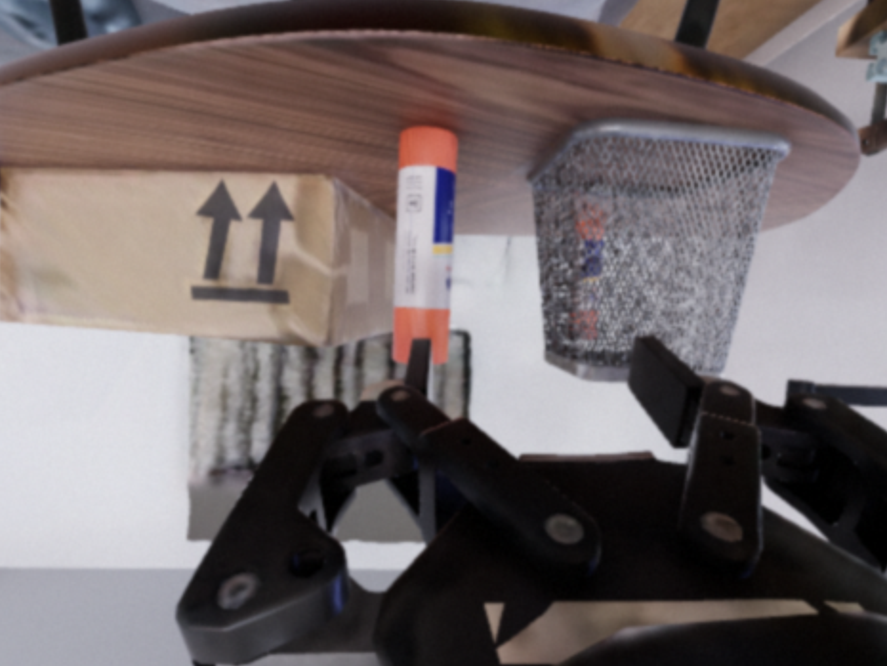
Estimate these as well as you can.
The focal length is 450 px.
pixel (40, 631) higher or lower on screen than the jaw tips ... lower
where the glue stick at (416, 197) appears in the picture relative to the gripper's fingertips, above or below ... above
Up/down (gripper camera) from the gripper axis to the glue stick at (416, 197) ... up
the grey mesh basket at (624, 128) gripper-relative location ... right by 4.0 cm, up by 7.8 cm and forward by 3.7 cm
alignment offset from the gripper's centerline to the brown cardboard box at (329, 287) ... left by 10.6 cm and down by 1.2 cm
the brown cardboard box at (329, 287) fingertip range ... 16.1 cm
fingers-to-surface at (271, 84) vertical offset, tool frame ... up by 9.3 cm
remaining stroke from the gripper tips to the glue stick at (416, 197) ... 5.1 cm
